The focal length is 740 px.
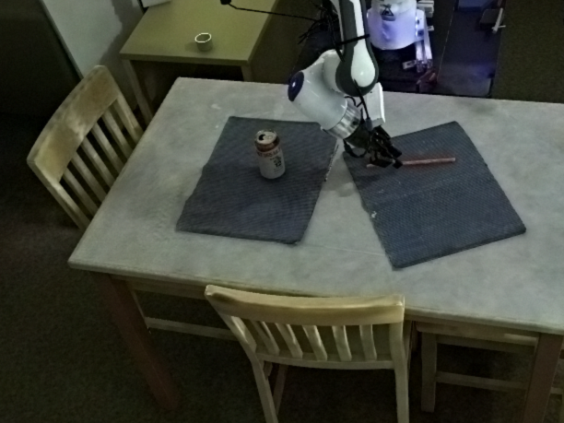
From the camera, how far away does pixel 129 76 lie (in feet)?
10.170

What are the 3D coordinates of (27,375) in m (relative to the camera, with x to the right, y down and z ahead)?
(-0.859, 0.557, 2.540)

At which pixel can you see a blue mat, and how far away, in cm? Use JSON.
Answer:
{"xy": [438, 202], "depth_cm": 179.5}

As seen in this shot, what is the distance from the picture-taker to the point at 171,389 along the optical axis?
231.7 cm

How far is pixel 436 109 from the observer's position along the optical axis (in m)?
2.046

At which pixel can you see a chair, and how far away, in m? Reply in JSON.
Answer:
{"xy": [365, 342], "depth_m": 1.652}

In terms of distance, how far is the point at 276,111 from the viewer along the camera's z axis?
2.136 meters

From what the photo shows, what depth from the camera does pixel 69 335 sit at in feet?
8.641

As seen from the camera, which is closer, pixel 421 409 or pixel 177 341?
pixel 421 409

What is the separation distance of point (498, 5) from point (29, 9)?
5.829 feet

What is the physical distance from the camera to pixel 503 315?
5.058 feet

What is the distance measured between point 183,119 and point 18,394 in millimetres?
1103

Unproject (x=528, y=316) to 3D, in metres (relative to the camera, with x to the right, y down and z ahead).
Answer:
(0.522, 0.222, 1.531)

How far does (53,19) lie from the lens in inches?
116.79

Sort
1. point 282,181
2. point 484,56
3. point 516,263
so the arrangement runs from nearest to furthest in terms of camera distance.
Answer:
point 516,263
point 282,181
point 484,56

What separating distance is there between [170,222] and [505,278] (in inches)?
32.55

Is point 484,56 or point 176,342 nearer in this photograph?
point 484,56

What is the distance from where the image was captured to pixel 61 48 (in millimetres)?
3048

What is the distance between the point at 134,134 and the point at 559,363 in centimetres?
150.2
